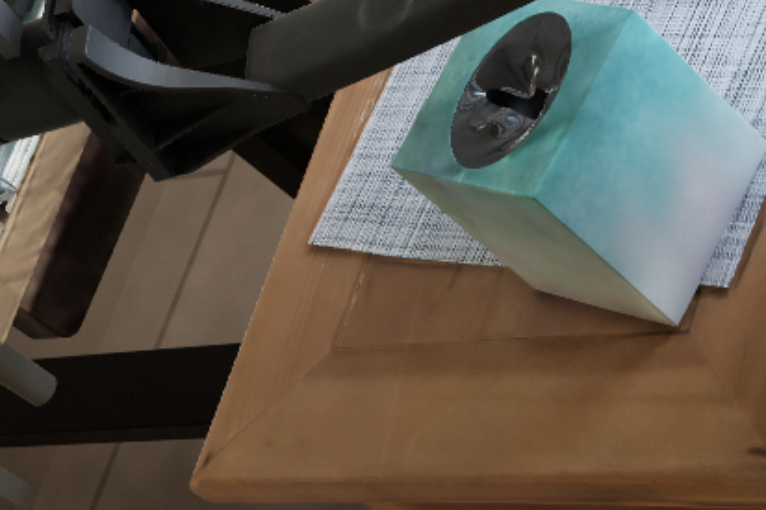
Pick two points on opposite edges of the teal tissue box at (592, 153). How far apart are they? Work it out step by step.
Actual span ~ 16.6 cm
Edge pixels: (443, 70), (726, 227)
Span in the image = sqrt((726 - 443)**2 + (227 - 70)**2) = 324 px
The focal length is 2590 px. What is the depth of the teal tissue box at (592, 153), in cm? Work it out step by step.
Depth = focal length * actual span / span in the image = 2590 * 16.6 / 324 = 132.7 cm
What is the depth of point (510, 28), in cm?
132.4
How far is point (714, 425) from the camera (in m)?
1.266
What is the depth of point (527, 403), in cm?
135.6
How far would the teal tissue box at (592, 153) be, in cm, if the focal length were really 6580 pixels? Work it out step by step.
Depth = focal length * actual span / span in the image = 6580 * 16.6 / 324 = 337.1 cm
